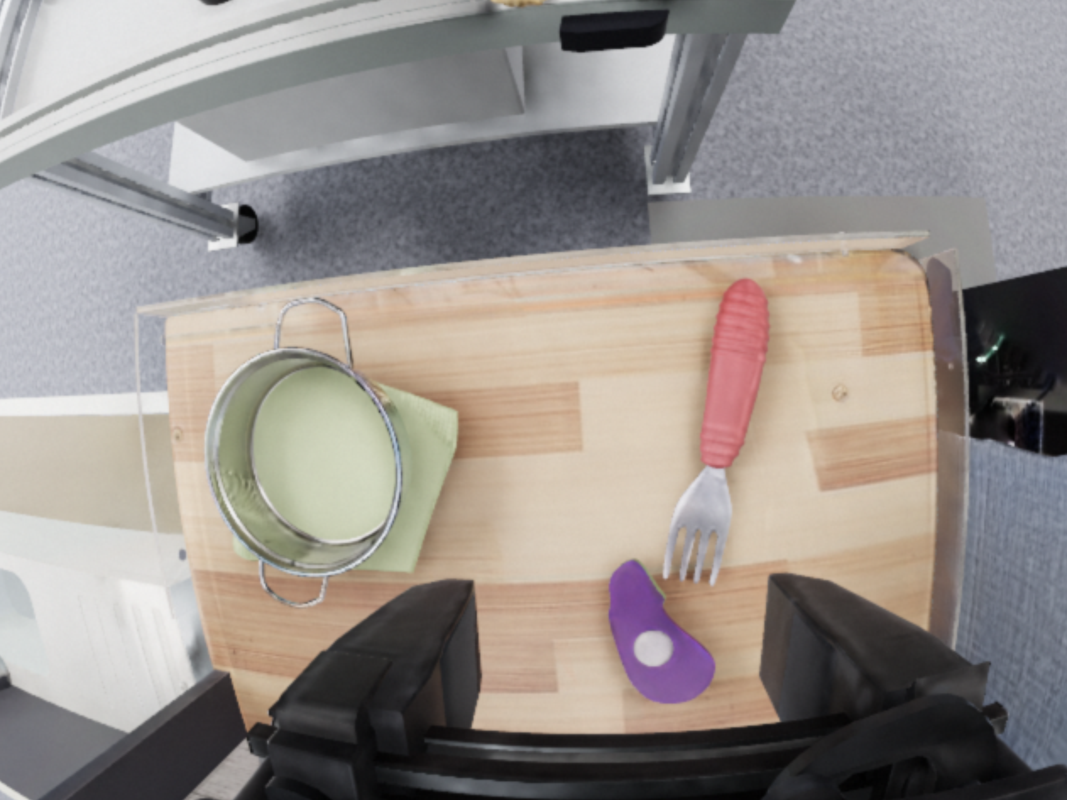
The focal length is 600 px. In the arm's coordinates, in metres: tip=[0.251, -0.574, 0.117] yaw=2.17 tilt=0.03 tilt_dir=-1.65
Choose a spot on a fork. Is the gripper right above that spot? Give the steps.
Fork: at (729, 369)
Going straight down, the gripper lands at: (612, 482)
Gap right in the image ≈ 0.047 m
Gap up in the image ≈ 0.049 m
Image right, in the arm's axes = (cos(yaw), sin(yaw)) = (cos(2.17), sin(2.17)) = (-0.564, 0.826)
Image up, in the arm's axes = (-sin(yaw), cos(yaw)) = (-0.826, -0.564)
Move = gap right × image right + gap up × image up = 0.047 × (-0.564, 0.826) + 0.049 × (-0.826, -0.564) = (-0.067, 0.011) m
Goal = tip + move = (0.251, -0.574) + (-0.067, 0.011) = (0.184, -0.563) m
Length of the move = √((-0.067)² + 0.011²) = 0.068 m
Lined up (within 0.02 m)? 0.068 ≥ 0.02, so no
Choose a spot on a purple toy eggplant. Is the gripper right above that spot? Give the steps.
Purple toy eggplant: at (660, 670)
Going straight down, the gripper lands at: (612, 482)
Gap right in the image ≈ 0.020 m
Gap up in the image ≈ -0.082 m
Image right, in the arm's axes = (cos(yaw), sin(yaw)) = (cos(2.17), sin(2.17)) = (-0.564, 0.826)
Image up, in the arm's axes = (-sin(yaw), cos(yaw)) = (-0.826, -0.564)
Move = gap right × image right + gap up × image up = 0.020 × (-0.564, 0.826) + (-0.082) × (-0.826, -0.564) = (0.056, 0.063) m
Goal = tip + move = (0.251, -0.574) + (0.056, 0.063) = (0.307, -0.511) m
Length of the move = √(0.056² + 0.063²) = 0.084 m
Lined up (within 0.02 m)? 0.084 ≥ 0.02, so no
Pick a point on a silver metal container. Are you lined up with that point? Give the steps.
Silver metal container: at (240, 489)
Going straight down, the gripper lands at: (612, 482)
Gap right in the image ≈ -0.166 m
Gap up in the image ≈ -0.005 m
Image right, in the arm's axes = (cos(yaw), sin(yaw)) = (cos(2.17), sin(2.17)) = (-0.564, 0.826)
Image up, in the arm's axes = (-sin(yaw), cos(yaw)) = (-0.826, -0.564)
Move = gap right × image right + gap up × image up = -0.166 × (-0.564, 0.826) + (-0.005) × (-0.826, -0.564) = (0.098, -0.134) m
Goal = tip + move = (0.251, -0.574) + (0.098, -0.134) = (0.349, -0.708) m
Length of the move = √(0.098² + (-0.134)²) = 0.166 m
Lined up (within 0.02 m)? 0.166 ≥ 0.02, so no
